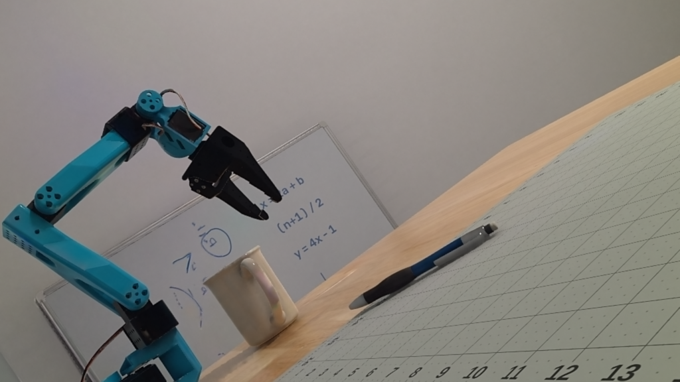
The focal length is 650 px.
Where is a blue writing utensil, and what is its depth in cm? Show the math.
Location: (387, 286)
Endpoints: (349, 308), (496, 224)
Apparent size = sqrt((496 - 349)^2 + (308 - 224)^2) = 169 px
Physical size ≈ 13.6 cm
Depth = focal length * physical size / apparent size = 650 * 13.6 / 169 = 52.3 cm
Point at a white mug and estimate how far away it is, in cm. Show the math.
Location: (269, 299)
Endpoints: (230, 263), (278, 334)
Apparent size = sqrt((278 - 230)^2 + (334 - 263)^2) = 86 px
Physical size ≈ 9.5 cm
Depth = focal length * physical size / apparent size = 650 * 9.5 / 86 = 71.8 cm
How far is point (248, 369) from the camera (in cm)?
63.5
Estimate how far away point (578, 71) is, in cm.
231.4
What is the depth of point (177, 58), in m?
1.806
